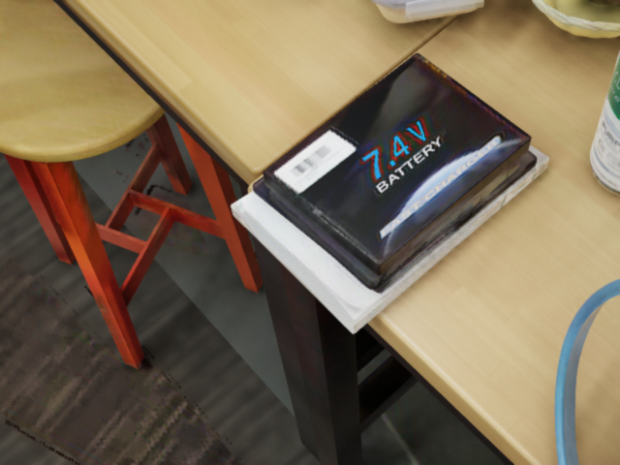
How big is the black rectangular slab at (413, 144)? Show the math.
Real size ≈ 17.0 cm
Opposite edges: (317, 226), (474, 94)
Apparent size = √((474 − 317)² + (226 − 94)²) = 205 px
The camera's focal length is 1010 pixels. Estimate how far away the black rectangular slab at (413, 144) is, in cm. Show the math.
Depth = focal length × real size ÷ apparent size = 1010 × 17.0 ÷ 205 = 83.8 cm
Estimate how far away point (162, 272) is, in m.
1.921
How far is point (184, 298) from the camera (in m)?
1.893
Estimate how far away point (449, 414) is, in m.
1.761
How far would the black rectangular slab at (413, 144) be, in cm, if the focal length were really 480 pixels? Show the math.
Depth = focal length × real size ÷ apparent size = 480 × 17.0 ÷ 205 = 39.8 cm
